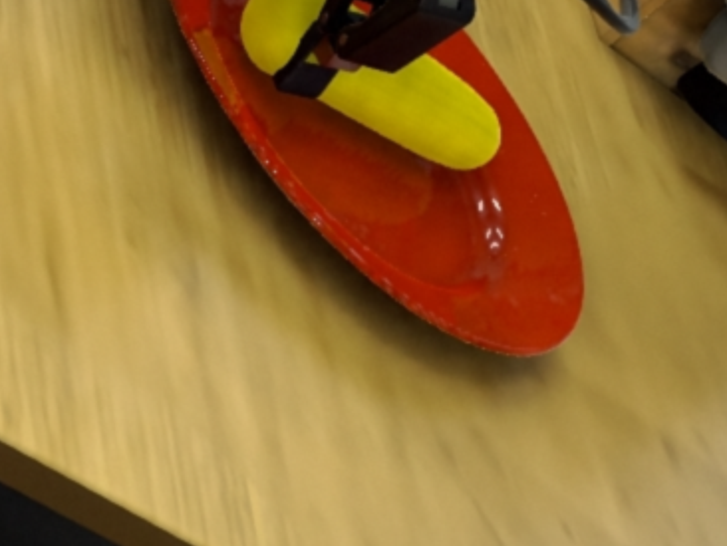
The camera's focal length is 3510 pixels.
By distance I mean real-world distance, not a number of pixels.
How long would a straight line from pixel [147, 118] to pixel [471, 312] be?
approx. 0.5 ft
What distance is pixel [471, 312] from the camera at?
approx. 4.7 ft
Check whether the distance from the camera to pixel [654, 28] exceeds 10 ft. Yes or no?
no
Estimate the real-world distance between pixel [654, 28] and pixel [453, 487].
approx. 1.6 ft
So how far away from us is pixel [567, 382] in this picture?
approx. 5.0 ft
